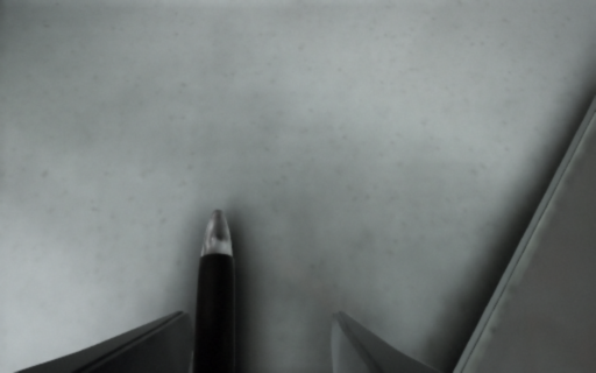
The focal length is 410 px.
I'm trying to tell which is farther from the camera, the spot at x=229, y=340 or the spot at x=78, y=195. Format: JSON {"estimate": "spot at x=78, y=195"}
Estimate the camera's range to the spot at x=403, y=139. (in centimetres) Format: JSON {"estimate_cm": 15.6}
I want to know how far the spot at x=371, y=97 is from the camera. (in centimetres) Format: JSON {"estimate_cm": 16.5}
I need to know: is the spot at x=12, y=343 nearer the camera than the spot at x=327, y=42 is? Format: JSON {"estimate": true}
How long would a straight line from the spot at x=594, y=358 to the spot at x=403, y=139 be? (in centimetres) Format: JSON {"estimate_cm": 8.8}
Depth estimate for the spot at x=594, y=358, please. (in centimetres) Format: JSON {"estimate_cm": 10.3}
